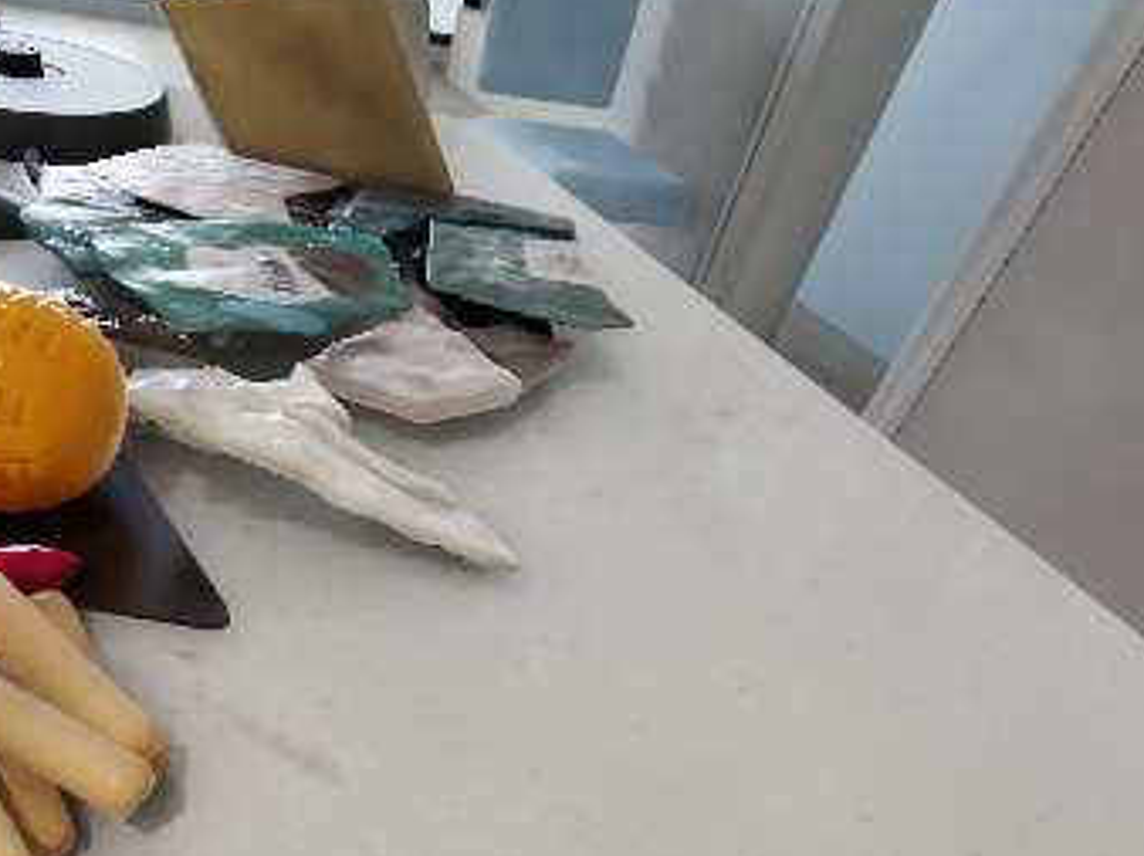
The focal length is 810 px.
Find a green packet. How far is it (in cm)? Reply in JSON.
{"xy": [238, 292], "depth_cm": 24.2}
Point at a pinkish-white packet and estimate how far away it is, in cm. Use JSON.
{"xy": [208, 181], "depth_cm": 31.1}
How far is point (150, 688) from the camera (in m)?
0.159
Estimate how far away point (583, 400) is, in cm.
28.6
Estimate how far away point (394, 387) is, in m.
0.230
